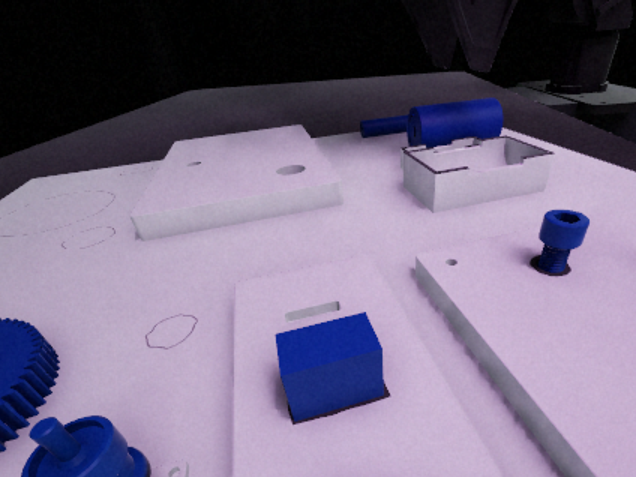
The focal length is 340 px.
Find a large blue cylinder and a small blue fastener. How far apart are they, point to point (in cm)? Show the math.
Large blue cylinder: at (444, 122), depth ~ 22.7 cm
Small blue fastener: at (558, 228), depth ~ 10.2 cm
Difference across the image ~ 8.6 cm
Depth difference = 22.7 - 10.2 = 12.5 cm
Straight-line distance = sqrt(difference across the image**2 + depth difference**2) = sqrt(8.6**2 + 12.5**2) = 15.2 cm
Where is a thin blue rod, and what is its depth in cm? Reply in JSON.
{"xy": [392, 125], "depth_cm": 29.3}
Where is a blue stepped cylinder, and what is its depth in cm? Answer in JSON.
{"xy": [59, 468], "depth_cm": 5.4}
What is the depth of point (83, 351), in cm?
11.0
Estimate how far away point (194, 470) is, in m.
0.08
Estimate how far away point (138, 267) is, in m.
0.15
